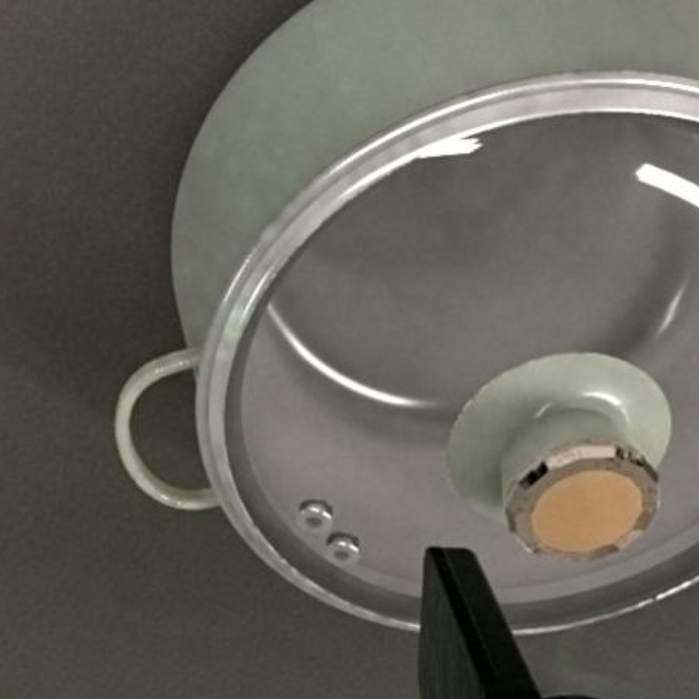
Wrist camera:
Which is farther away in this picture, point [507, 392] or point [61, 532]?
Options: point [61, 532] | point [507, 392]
point [61, 532]
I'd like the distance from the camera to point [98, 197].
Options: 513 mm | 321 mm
513 mm
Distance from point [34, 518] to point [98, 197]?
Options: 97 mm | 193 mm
193 mm
